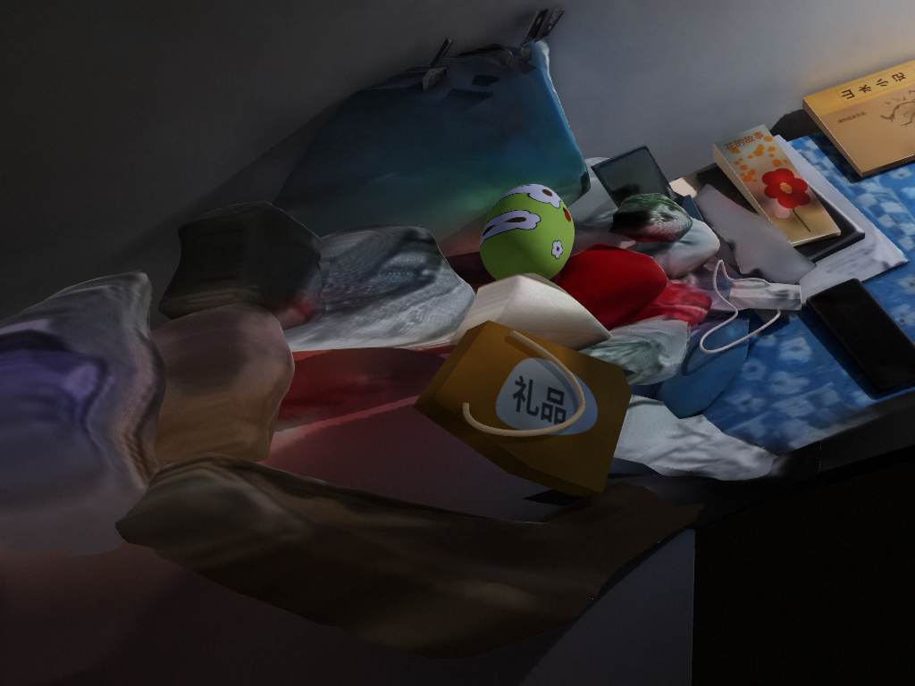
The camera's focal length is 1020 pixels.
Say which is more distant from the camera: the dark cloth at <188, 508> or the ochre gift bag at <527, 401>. ochre gift bag
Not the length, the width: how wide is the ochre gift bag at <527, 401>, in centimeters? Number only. 14.3
